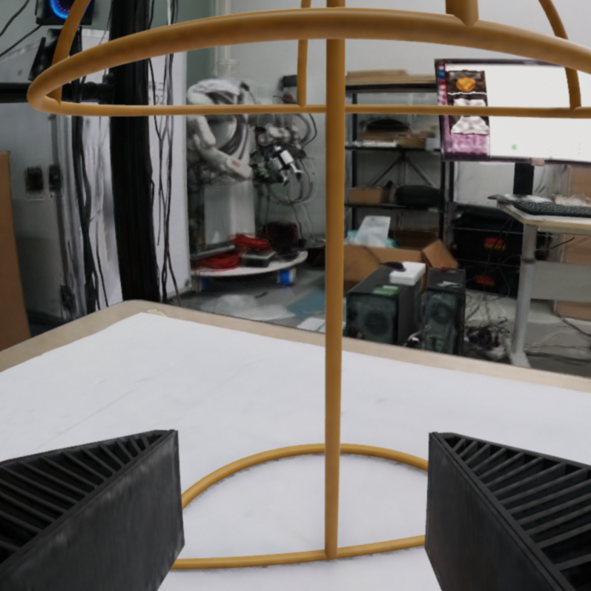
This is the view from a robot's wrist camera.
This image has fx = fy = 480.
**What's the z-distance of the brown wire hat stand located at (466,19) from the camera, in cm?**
4.8 cm

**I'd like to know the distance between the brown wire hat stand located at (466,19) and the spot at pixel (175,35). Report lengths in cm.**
3.5 cm

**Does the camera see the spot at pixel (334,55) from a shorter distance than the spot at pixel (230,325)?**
yep

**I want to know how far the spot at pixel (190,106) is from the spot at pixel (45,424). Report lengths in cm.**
22.5 cm

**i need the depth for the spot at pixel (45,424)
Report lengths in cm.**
28.1 cm

